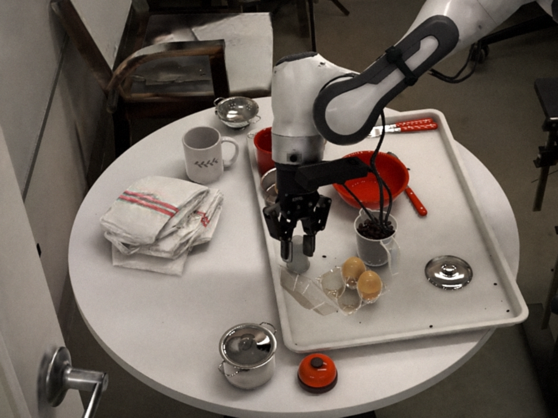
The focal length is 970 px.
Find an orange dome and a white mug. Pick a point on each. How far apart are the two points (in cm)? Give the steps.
Orange dome: at (320, 372), depth: about 167.3 cm
White mug: at (196, 140), depth: about 211.5 cm
Gap across the image: about 49.5 cm
Depth gap = 211.5 - 167.3 = 44.2 cm
Distance = sqrt(gap across the image^2 + depth gap^2) = sqrt(49.5^2 + 44.2^2) = 66.4 cm
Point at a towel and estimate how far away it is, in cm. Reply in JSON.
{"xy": [146, 202], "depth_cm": 194.4}
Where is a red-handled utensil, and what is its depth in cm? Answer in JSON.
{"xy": [427, 127], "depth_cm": 219.5}
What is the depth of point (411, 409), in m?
2.519
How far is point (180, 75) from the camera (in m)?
2.926
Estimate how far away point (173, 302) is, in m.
1.853
